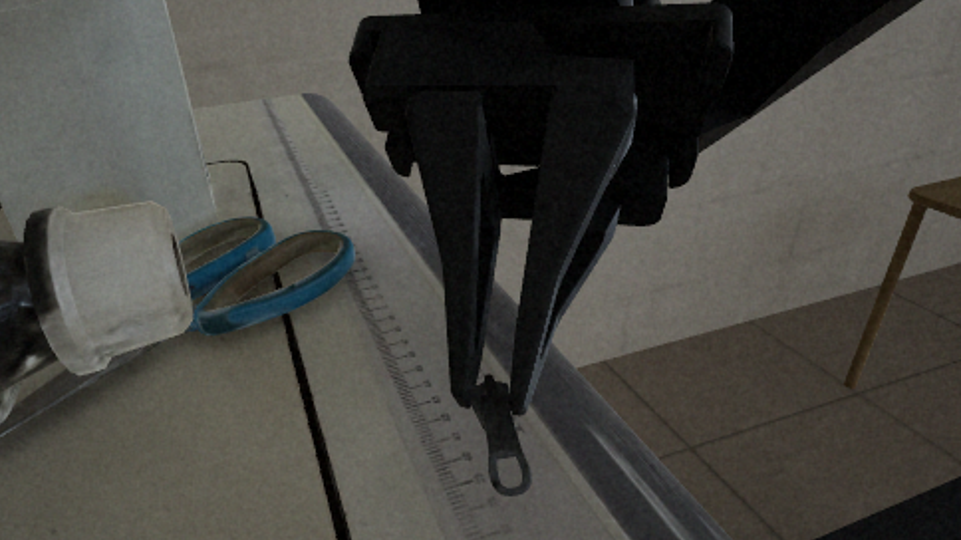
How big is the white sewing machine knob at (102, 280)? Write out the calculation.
Real span ≈ 1.7 cm
Edge pixels: (31, 299), (182, 261)
Span in pixels = √((182 − 31)² + (299 − 261)²) = 156 px
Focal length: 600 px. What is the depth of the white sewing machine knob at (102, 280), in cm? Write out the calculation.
Distance from the camera = focal length × real span / span in pixels = 600 × 1.7 / 156 = 6.5 cm
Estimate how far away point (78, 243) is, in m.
0.06
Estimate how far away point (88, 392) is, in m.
0.24
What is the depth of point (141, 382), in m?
0.25
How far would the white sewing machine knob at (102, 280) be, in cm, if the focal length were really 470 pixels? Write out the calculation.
Distance from the camera = focal length × real span / span in pixels = 470 × 1.7 / 156 = 5.1 cm
